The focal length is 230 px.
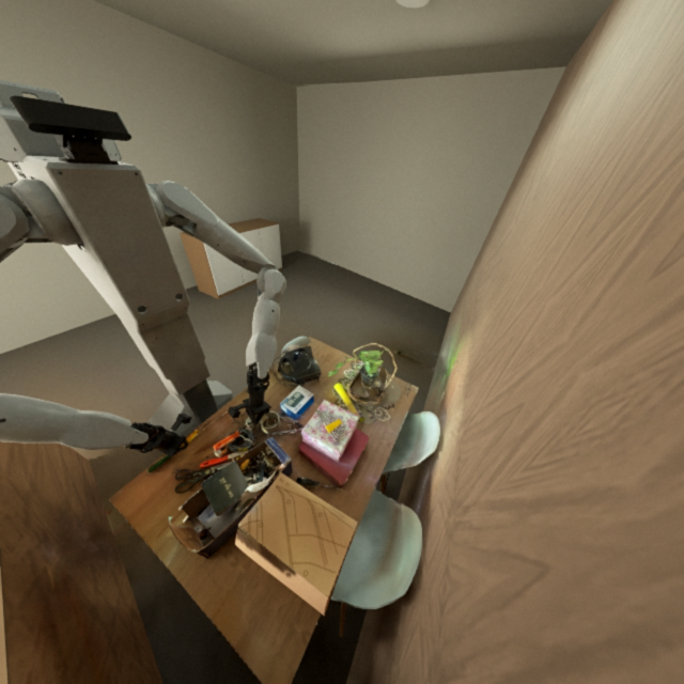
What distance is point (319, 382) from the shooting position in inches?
50.67

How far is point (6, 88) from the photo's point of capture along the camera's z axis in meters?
0.54

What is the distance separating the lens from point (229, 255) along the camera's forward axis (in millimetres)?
923

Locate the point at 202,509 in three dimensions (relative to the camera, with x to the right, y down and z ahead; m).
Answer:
(-0.490, 0.588, 0.792)

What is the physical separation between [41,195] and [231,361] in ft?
6.33

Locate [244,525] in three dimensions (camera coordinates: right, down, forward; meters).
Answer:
(-0.283, 0.530, 0.651)

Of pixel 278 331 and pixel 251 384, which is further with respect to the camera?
pixel 278 331

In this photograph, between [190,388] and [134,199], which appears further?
[190,388]

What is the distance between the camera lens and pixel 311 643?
1.05 meters

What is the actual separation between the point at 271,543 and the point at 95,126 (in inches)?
44.03

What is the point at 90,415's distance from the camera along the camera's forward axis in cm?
62.0

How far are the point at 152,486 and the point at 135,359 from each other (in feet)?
6.57

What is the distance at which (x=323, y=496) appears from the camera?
859 mm

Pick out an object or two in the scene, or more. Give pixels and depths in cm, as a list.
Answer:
- wicker basket [376,393]: 124.9 cm
- open cardboard box [189,537]: 68.8 cm
- black sandwich maker [305,367]: 125.8 cm
- brown cardboard box [312,554]: 62.6 cm

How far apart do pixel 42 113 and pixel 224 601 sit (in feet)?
4.07

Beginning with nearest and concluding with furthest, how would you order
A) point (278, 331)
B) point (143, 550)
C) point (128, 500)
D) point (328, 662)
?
point (128, 500)
point (328, 662)
point (143, 550)
point (278, 331)

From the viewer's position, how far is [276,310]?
0.94m

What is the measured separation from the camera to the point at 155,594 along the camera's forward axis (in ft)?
3.65
